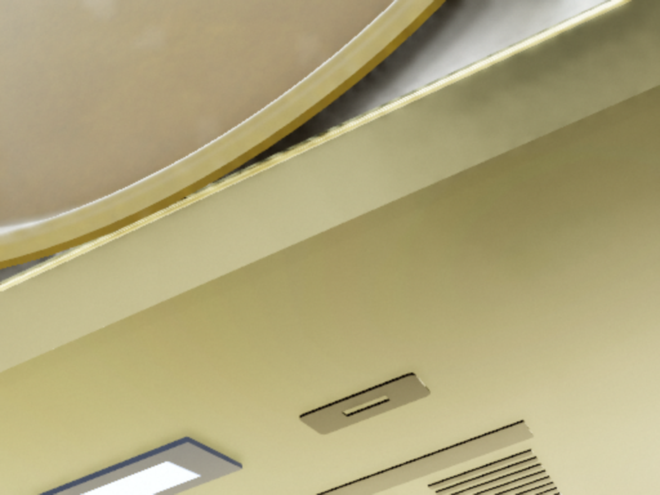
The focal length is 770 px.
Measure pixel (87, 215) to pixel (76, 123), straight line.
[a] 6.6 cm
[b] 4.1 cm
[a] 6.6 cm

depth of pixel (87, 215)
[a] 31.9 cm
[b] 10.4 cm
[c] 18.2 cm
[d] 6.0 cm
[c] 18.2 cm

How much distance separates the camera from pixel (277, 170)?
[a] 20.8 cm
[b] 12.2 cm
[a] 20.8 cm

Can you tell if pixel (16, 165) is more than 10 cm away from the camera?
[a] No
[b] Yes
[b] Yes

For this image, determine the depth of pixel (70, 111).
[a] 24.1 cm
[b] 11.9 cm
[a] 24.1 cm

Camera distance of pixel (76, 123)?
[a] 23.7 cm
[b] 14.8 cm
[a] 23.7 cm

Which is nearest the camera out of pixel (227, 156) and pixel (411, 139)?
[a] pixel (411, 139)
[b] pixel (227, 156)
[b] pixel (227, 156)

